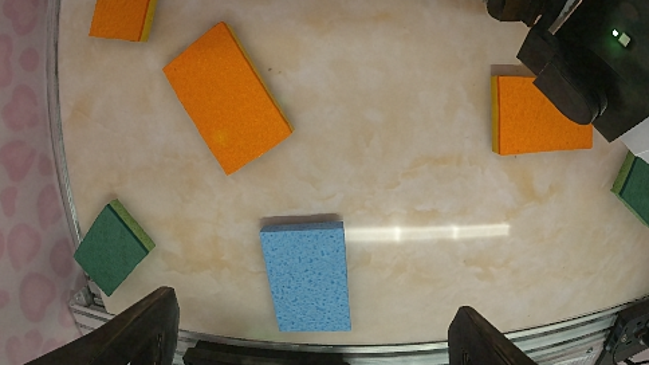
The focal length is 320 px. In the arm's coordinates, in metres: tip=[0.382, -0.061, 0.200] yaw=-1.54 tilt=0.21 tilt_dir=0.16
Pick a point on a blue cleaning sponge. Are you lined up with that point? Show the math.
Blue cleaning sponge: pixel (302, 270)
Where the gripper would land: (332, 170)
Error right in the picture ≈ -0.020 m
Error up in the picture ≈ -0.092 m
Picture right, in the arm's axes = (cos(yaw), sin(yaw)) = (cos(-1.54), sin(-1.54)) = (0.031, -1.000)
Picture up, in the arm's axes = (-sin(yaw), cos(yaw)) = (1.000, 0.031)
Move = error right * picture right + error up * picture up = -0.020 * (0.031, -1.000) + (-0.092) * (1.000, 0.031) = (-0.093, 0.017) m
New position = tip + move = (0.382, -0.061) + (-0.093, 0.017) = (0.289, -0.044) m
Distance to move = sqrt((-0.093)^2 + 0.017^2) = 0.095 m
Lined up (within 0.02 m)? 0.095 >= 0.02, so no
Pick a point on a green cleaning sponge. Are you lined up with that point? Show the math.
Green cleaning sponge: pixel (128, 248)
Where the gripper would land: (332, 170)
Error right in the picture ≈ -0.207 m
Error up in the picture ≈ -0.097 m
Picture right, in the arm's axes = (cos(yaw), sin(yaw)) = (cos(-1.54), sin(-1.54)) = (0.031, -1.000)
Picture up, in the arm's axes = (-sin(yaw), cos(yaw)) = (1.000, 0.031)
Move = error right * picture right + error up * picture up = -0.207 * (0.031, -1.000) + (-0.097) * (1.000, 0.031) = (-0.103, 0.204) m
New position = tip + move = (0.382, -0.061) + (-0.103, 0.204) = (0.279, 0.143) m
Distance to move = sqrt((-0.103)^2 + 0.204^2) = 0.229 m
Lined up (within 0.02 m)? 0.229 >= 0.02, so no
